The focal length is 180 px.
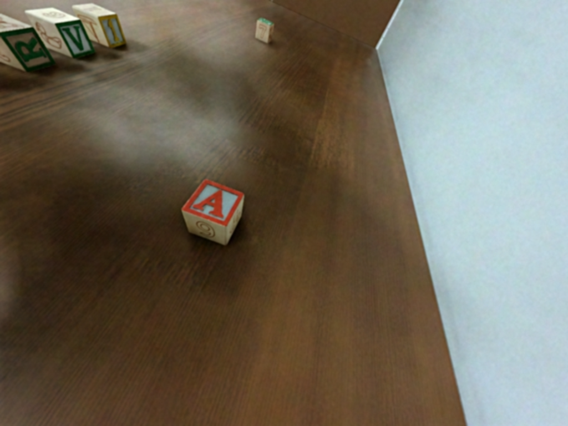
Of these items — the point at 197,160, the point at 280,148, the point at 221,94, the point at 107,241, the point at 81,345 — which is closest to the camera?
the point at 81,345

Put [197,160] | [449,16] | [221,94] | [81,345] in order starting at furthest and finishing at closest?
[449,16] → [221,94] → [197,160] → [81,345]

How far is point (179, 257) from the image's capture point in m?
0.125

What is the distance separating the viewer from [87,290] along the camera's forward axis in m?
0.103

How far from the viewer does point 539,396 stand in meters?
0.095

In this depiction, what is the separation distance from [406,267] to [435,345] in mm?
59

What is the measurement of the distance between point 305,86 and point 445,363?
405 mm

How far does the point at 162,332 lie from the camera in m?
0.102

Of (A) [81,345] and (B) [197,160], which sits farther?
(B) [197,160]

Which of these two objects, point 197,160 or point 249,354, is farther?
point 197,160

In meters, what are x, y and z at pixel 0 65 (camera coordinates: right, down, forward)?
(-0.270, -0.140, 0.175)

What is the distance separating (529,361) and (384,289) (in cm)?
7.6

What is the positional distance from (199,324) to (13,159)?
0.179 metres

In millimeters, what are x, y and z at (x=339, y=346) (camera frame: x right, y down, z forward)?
(37, 89, 121)

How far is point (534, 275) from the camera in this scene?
11.2cm

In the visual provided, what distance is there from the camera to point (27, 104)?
159 millimetres

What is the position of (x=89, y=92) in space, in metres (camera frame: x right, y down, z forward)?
(-0.198, -0.123, 0.186)

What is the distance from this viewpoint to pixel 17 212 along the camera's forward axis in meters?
0.115

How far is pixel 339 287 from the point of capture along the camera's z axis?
0.144m

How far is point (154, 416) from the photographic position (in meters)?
0.086

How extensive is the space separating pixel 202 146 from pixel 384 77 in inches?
22.50

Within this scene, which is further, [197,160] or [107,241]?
[197,160]
